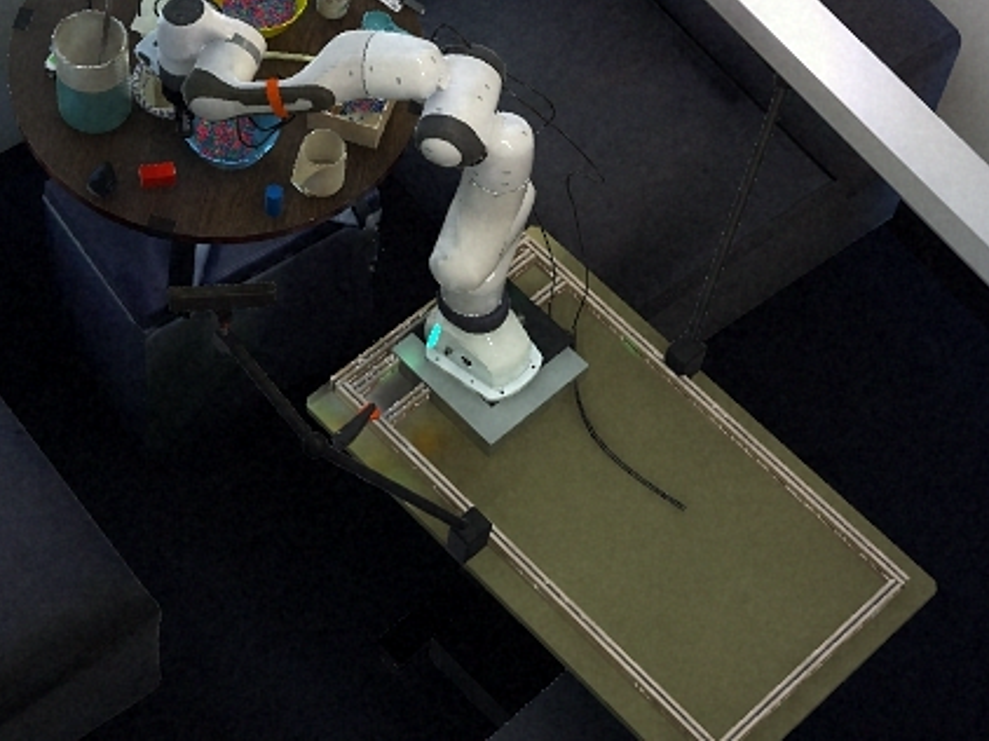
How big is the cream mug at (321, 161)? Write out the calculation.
True size: about 11.5 cm
Opposite edges: (313, 194), (330, 131)
Size in pixels = sqrt((330 - 313)^2 + (194 - 131)^2) = 65 px
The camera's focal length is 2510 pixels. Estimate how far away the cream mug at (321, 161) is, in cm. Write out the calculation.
Distance = focal length * true size / size in pixels = 2510 * 11.5 / 65 = 444.1 cm
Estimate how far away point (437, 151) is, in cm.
396.0
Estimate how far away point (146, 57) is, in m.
4.205
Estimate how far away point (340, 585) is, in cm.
514.1
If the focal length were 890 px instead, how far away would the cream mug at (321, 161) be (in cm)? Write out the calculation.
Distance = focal length * true size / size in pixels = 890 * 11.5 / 65 = 157.5 cm
